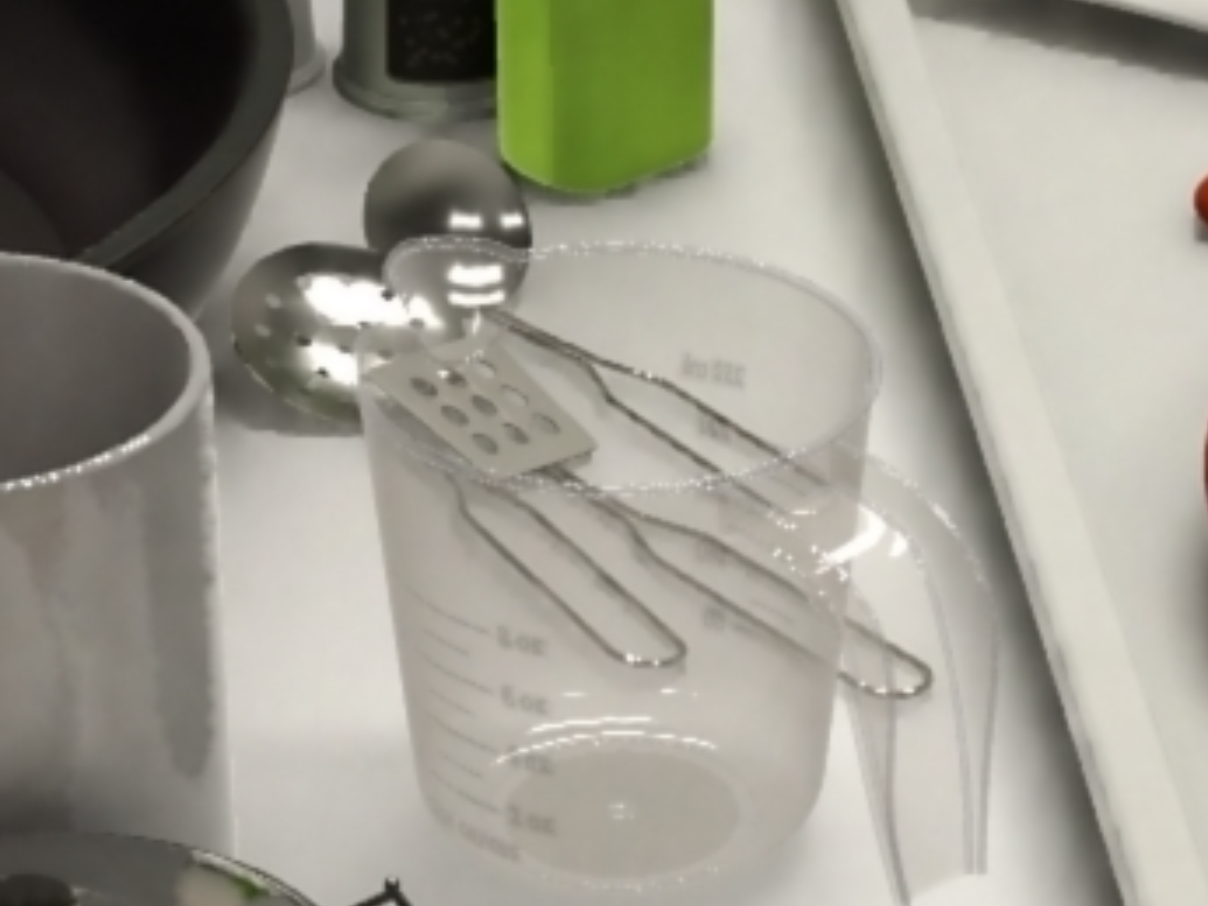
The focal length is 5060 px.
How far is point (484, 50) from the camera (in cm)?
106.0
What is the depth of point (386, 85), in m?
1.062
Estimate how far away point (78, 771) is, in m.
0.758
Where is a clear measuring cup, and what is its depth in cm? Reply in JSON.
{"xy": [621, 655], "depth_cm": 77.5}
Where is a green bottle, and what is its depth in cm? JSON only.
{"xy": [568, 1], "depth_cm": 101.2}
